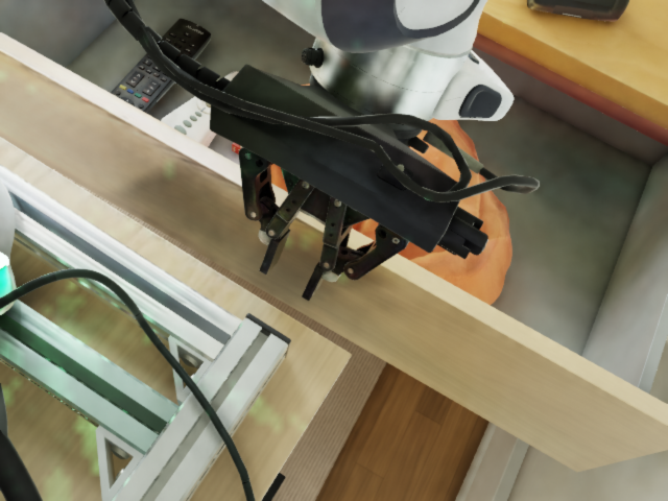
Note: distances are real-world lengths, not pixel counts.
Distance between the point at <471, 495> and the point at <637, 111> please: Around 75.3 cm.
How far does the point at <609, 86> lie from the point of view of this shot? Roughly 63.2 cm.
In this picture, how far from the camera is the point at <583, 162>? 86.4 cm or so.
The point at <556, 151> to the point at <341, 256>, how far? Best guess: 50.3 cm.
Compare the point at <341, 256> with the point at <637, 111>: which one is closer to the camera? It's the point at <341, 256>.
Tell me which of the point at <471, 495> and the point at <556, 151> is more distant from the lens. The point at <471, 495> is the farther one.
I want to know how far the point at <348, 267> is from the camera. Close to 47.2 cm.
